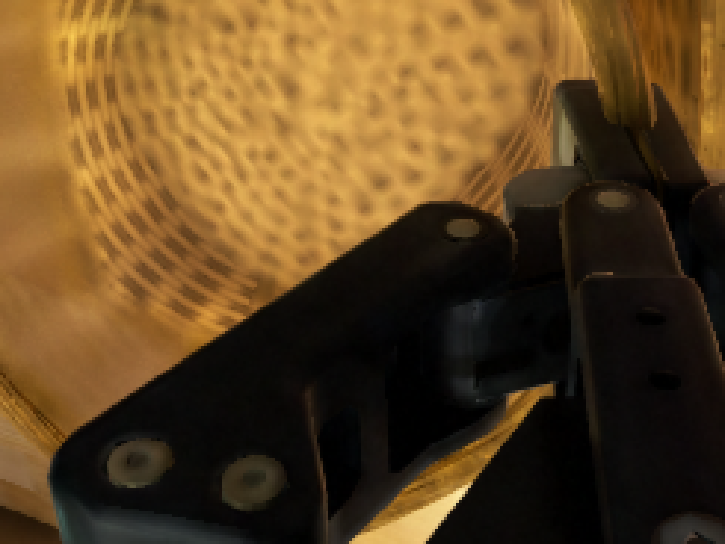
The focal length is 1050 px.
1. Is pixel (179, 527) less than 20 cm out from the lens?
yes
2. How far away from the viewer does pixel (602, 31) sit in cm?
Its depth is about 14.0 cm.
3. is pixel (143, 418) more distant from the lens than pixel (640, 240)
no
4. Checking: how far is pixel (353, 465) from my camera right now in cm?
11.3 cm, roughly.
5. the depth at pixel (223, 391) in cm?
About 9.7 cm from the camera.
